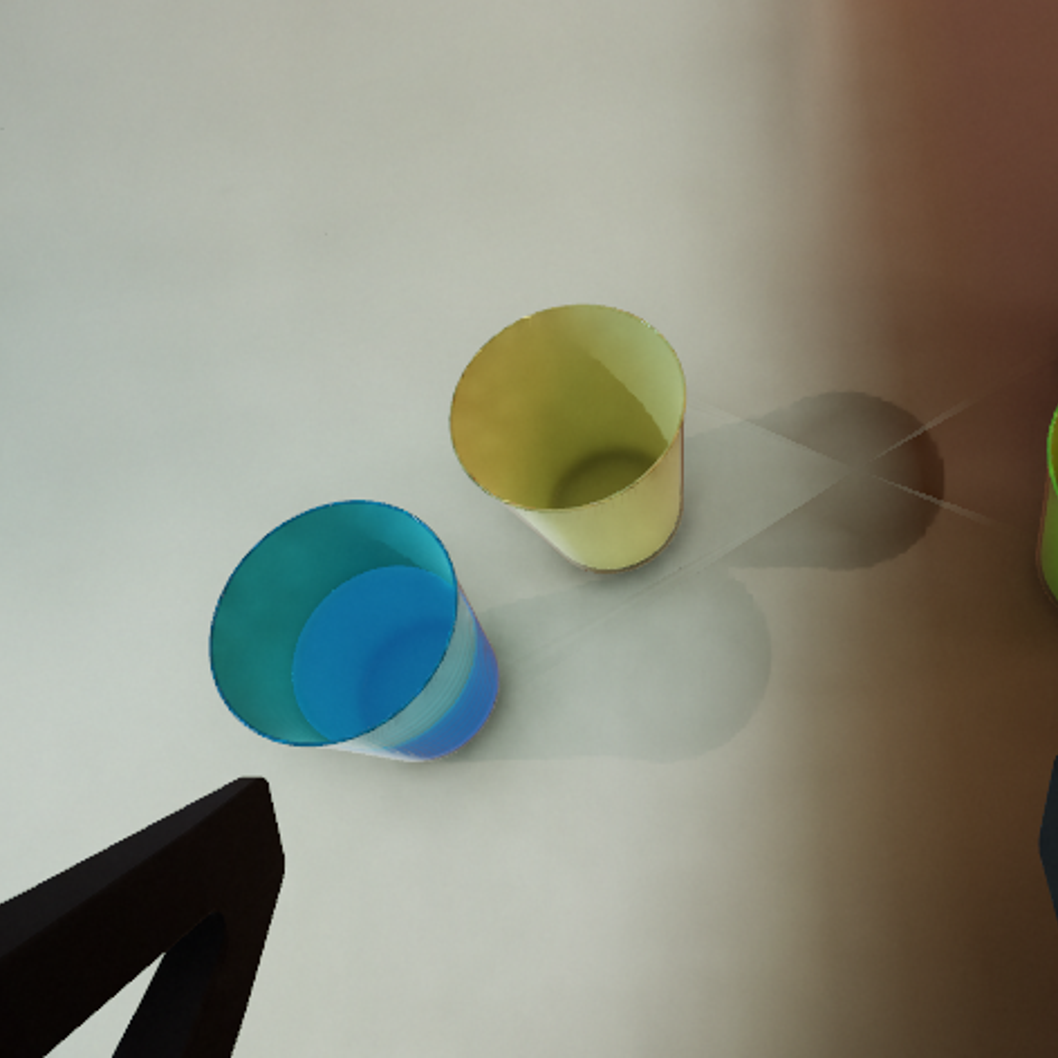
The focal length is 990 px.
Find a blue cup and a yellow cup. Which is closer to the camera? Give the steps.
Blue cup: pixel (404, 639), depth ≈ 32.7 cm
Yellow cup: pixel (548, 418), depth ≈ 36.6 cm
Comparison: 32.7 < 36.6
Closer: blue cup
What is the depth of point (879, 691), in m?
0.343
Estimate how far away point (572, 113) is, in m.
0.482
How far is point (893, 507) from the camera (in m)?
0.371
